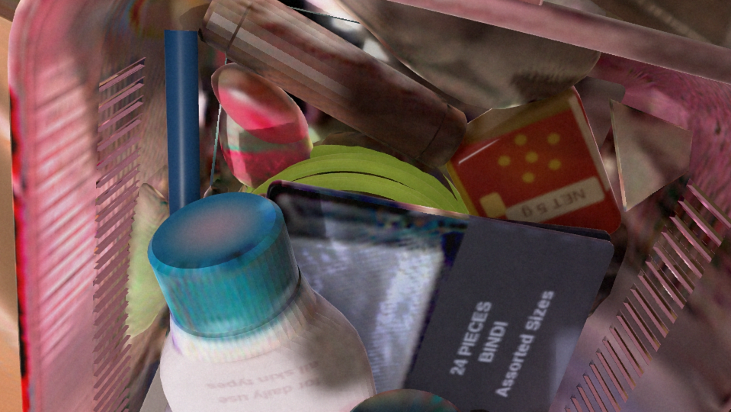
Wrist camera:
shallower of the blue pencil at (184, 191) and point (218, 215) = Point (218, 215)
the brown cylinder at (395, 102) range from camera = 15.7 cm
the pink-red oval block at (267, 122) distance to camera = 16.5 cm
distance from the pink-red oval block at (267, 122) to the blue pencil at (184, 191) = 2.6 cm
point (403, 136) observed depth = 16.0 cm
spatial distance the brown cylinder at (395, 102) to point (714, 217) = 7.4 cm
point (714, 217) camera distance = 14.9 cm
